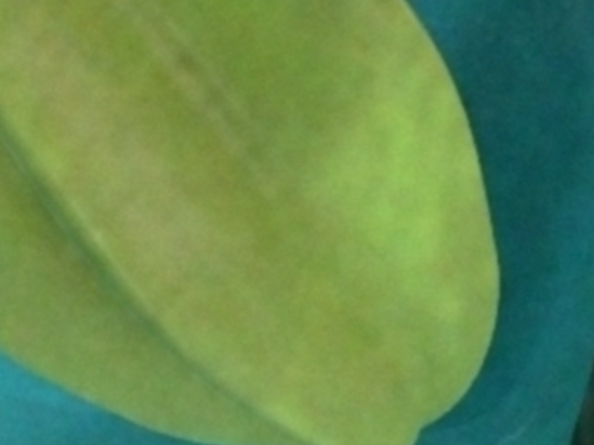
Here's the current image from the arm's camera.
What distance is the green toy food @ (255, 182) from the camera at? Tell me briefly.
I'd say 13.7 centimeters.
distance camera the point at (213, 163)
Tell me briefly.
The camera is 13.3 centimeters from the point at (213, 163).
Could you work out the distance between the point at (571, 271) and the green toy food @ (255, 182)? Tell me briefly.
5.5 centimeters or so.
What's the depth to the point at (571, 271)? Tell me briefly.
The camera is 18.0 centimeters from the point at (571, 271).
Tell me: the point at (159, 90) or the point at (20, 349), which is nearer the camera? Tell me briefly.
The point at (159, 90) is the nearer one.
